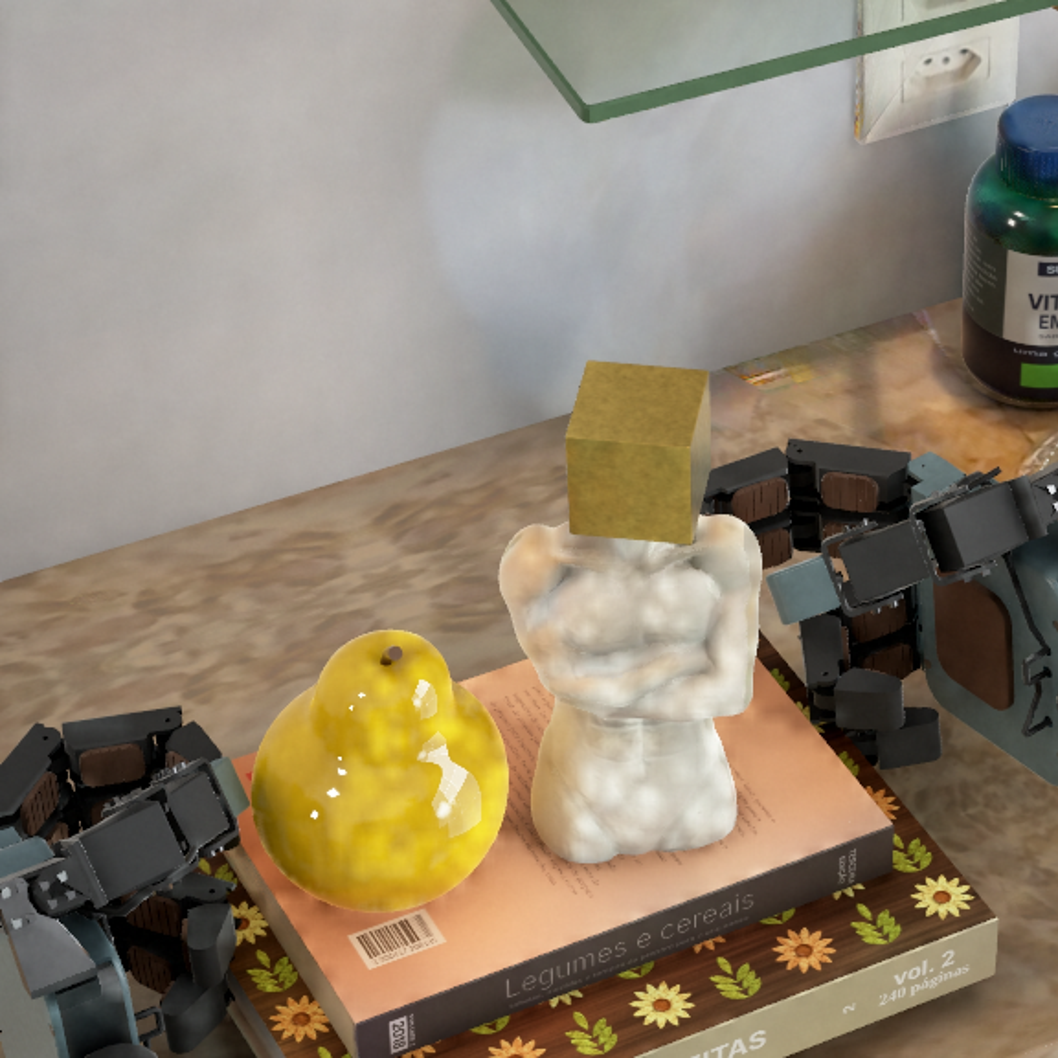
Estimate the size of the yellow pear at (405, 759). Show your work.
Actual span ≈ 9.7 cm
Endpoints: (287, 877), (472, 693)
Apparent span = √((472 - 287)² + (877 - 693)²) = 261 px
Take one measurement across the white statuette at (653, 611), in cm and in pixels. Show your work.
Actual span ≈ 9.2 cm
Endpoints: (509, 611), (758, 611)
Apparent span = 758 - 509 = 249 px
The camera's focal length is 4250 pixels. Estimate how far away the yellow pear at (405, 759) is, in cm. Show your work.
Distance = focal length × actual span / apparent span = 4250 × 9.7 / 261 = 158.0 cm
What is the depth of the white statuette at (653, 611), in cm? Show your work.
Distance = focal length × actual span / apparent span = 4250 × 9.2 / 249 = 157.0 cm
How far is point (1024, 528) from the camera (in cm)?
165.0
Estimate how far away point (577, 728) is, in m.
1.596
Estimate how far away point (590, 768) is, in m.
1.602
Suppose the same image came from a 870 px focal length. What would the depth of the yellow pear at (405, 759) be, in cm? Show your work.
Distance = focal length × actual span / apparent span = 870 × 9.7 / 261 = 32.3 cm
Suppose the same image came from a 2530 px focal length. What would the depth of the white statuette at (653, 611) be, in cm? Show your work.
Distance = focal length × actual span / apparent span = 2530 × 9.2 / 249 = 93.5 cm
